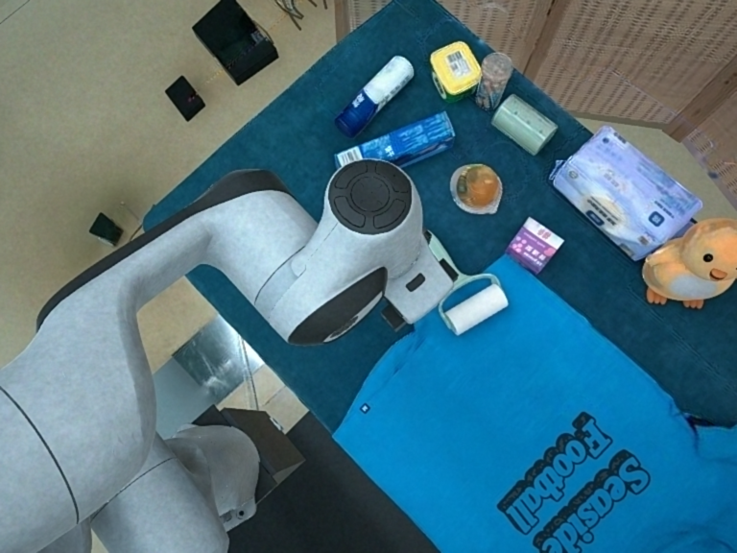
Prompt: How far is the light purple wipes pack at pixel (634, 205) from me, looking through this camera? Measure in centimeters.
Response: roughly 97.4 centimeters

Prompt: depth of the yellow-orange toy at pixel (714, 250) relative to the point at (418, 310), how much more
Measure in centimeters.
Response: roughly 22.9 centimeters

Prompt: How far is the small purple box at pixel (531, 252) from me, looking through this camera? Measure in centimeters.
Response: roughly 102.7 centimeters

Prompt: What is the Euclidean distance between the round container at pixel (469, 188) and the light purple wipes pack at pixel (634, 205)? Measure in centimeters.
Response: roughly 26.5 centimeters

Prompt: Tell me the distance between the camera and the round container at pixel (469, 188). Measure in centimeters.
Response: roughly 105.9 centimeters

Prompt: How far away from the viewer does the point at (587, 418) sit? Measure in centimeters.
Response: roughly 100.4 centimeters

